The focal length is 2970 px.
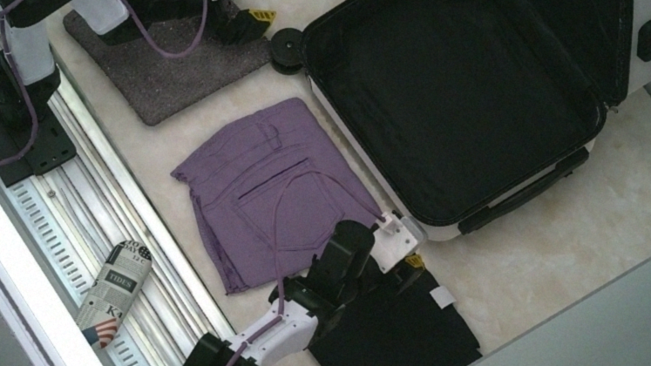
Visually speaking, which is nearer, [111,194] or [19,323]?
[19,323]

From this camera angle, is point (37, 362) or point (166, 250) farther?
point (166, 250)

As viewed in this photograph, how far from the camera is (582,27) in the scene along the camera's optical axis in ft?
13.685

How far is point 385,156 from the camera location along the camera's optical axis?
167.83 inches

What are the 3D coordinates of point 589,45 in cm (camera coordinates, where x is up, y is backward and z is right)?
(19.3, -418.6, 37.2)

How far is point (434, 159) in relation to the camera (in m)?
4.259

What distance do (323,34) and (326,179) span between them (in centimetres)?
21.0

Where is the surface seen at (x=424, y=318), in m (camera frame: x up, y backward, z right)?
(-0.190, -4.166, 0.139)

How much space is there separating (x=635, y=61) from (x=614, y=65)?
0.054 m

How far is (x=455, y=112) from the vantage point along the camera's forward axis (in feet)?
14.068

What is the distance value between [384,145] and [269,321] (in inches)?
20.98

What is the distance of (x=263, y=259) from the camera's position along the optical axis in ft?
13.808

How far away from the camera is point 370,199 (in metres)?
4.247

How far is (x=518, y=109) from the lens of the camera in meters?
4.293

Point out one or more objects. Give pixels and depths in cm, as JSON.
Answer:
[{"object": "newspaper print glasses case", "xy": [93, 315], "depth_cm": 414.0}, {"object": "open suitcase", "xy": [432, 92], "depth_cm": 430.0}]

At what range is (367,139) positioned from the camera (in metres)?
4.273

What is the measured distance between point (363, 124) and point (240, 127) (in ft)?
0.587
